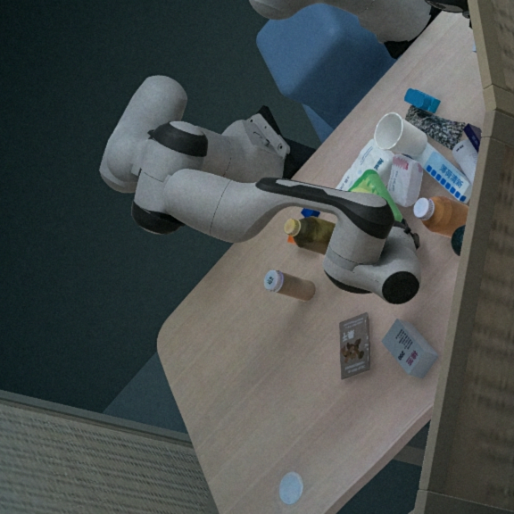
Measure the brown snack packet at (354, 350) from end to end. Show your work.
Physical size ≈ 12.0 cm
Edge pixels: (354, 316), (355, 375)
Size in the image = sqrt((355 - 354)^2 + (375 - 316)^2) = 59 px
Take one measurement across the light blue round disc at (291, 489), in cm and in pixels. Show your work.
Physical size ≈ 6.9 cm
Edge pixels: (291, 471), (291, 504)
Size in the image = 504 - 471 = 33 px
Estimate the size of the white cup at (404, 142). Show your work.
Physical size ≈ 10.6 cm
Edge pixels: (377, 123), (421, 154)
Size in the image = sqrt((421 - 377)^2 + (154 - 123)^2) = 54 px
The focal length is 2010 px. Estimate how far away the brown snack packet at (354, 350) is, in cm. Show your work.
Distance from the camera = focal length * physical size / size in the image = 2010 * 12.0 / 59 = 408.8 cm
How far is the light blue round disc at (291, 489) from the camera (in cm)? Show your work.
Distance from the camera = focal length * physical size / size in the image = 2010 * 6.9 / 33 = 420.3 cm
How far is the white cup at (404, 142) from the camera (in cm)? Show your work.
Distance from the camera = focal length * physical size / size in the image = 2010 * 10.6 / 54 = 394.6 cm
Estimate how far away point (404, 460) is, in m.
4.491
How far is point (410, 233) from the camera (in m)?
3.931
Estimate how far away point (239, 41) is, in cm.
580.6
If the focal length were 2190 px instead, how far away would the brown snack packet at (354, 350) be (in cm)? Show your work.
Distance from the camera = focal length * physical size / size in the image = 2190 * 12.0 / 59 = 445.4 cm
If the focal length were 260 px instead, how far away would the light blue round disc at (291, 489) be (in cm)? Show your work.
Distance from the camera = focal length * physical size / size in the image = 260 * 6.9 / 33 = 54.4 cm
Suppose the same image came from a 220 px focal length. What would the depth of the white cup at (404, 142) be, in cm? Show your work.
Distance from the camera = focal length * physical size / size in the image = 220 * 10.6 / 54 = 43.2 cm
